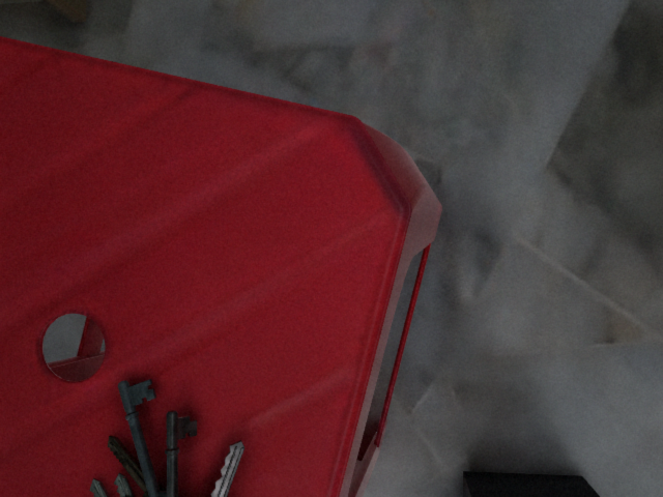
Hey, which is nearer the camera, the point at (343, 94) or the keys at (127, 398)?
The keys at (127, 398)
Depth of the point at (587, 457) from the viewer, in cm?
64.7 centimetres
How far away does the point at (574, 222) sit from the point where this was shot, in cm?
65.4 centimetres
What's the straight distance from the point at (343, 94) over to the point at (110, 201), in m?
0.487 metres
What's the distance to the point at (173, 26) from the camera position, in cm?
71.9 centimetres
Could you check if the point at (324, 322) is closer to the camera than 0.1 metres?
No
